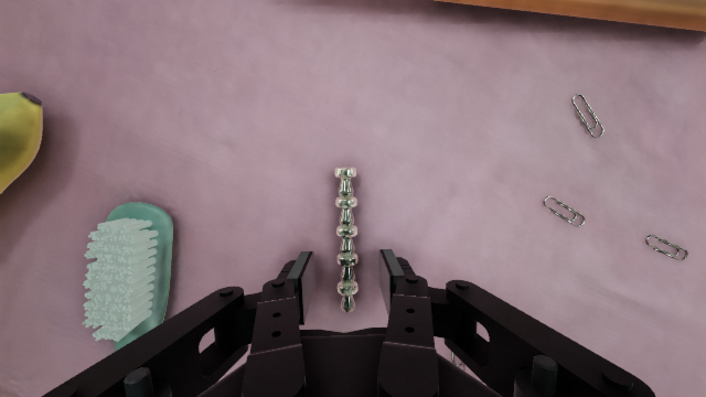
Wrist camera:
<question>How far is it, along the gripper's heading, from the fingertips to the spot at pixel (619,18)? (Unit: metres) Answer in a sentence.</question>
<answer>In the gripper's forward direction, the gap from the tips to the spot at pixel (619,18) measures 0.005 m.</answer>
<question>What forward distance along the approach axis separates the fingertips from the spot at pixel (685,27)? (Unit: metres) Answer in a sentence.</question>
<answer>Along the gripper's pointing direction, the spot at pixel (685,27) lies ahead of the fingertips by 0.006 m.</answer>
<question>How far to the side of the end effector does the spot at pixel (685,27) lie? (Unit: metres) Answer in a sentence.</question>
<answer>Taken left-right from the claw, the spot at pixel (685,27) is located 0.173 m right.</answer>
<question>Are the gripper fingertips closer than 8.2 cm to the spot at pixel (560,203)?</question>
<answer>No.</answer>
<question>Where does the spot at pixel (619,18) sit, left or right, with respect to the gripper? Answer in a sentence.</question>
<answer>Measured against the claw, the spot at pixel (619,18) lies right.</answer>
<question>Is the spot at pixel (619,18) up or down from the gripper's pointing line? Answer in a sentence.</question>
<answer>In the end effector's frame, the vertical direction toward the spot at pixel (619,18) is up.</answer>
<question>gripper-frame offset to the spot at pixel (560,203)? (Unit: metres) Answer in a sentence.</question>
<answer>The TCP reaches the spot at pixel (560,203) after a tool-frame translation of 0.124 m right, 0.035 m up and 0.011 m forward.</answer>
